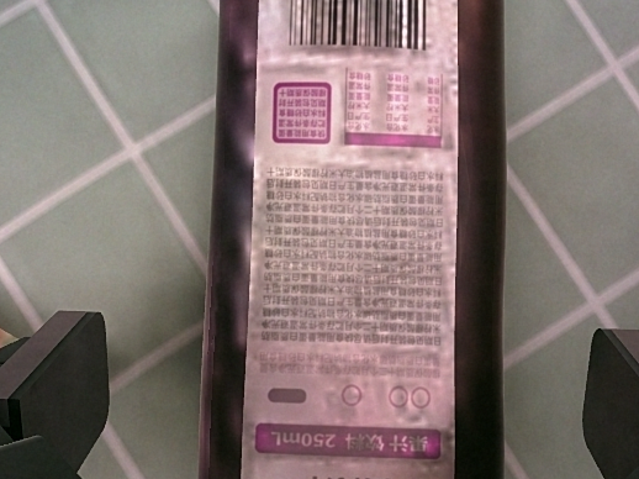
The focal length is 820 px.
side offset from the jaws to the spot at pixel [273, 69] (cm; count right as positive): -1.5
gripper line to the spot at pixel [247, 242], vertical (wrist cam) (cm; use signs: + is up): +1.7
the spot at pixel [486, 231] vertical displacement from fingertip boresight, wrist camera (cm; use signs: + is up): +1.9
gripper lateral delta to the spot at pixel [247, 242] (cm; positive means right): -2.0
the spot at pixel [273, 69] vertical misalignment, end effector frame (cm; use signs: + is up): +5.0
lateral correction for the spot at pixel [486, 231] (cm; positive means right): +2.8
